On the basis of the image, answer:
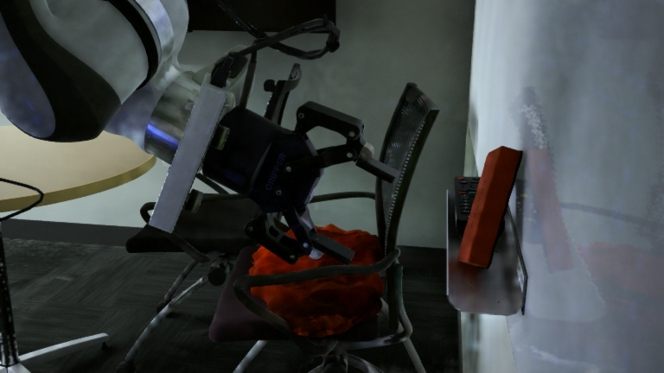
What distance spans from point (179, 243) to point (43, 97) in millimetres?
1471

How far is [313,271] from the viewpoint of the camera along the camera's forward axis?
1378mm

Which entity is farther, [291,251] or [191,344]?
[191,344]

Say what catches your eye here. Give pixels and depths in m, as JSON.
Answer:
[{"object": "chair", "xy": [245, 325], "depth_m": 1.454}, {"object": "orange eraser", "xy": [487, 216], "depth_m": 0.600}]

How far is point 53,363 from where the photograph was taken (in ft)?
7.217

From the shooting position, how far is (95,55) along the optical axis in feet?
1.627

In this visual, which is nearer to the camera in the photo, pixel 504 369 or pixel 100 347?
pixel 504 369

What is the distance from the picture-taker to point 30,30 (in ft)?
1.502

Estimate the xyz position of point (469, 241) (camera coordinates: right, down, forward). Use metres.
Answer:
(0.125, 0.050, 0.615)

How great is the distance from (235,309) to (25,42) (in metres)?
1.161

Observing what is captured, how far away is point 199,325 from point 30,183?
3.355ft

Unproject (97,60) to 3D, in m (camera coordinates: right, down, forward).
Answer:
(-0.173, -0.093, 0.497)

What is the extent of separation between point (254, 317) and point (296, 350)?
33.30 inches

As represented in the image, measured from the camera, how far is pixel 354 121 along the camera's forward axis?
1.968ft

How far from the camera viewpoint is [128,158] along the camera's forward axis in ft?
6.091

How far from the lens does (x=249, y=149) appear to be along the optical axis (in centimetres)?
59.6

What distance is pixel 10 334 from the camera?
1.993 metres

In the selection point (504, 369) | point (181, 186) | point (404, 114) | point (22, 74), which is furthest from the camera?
point (404, 114)
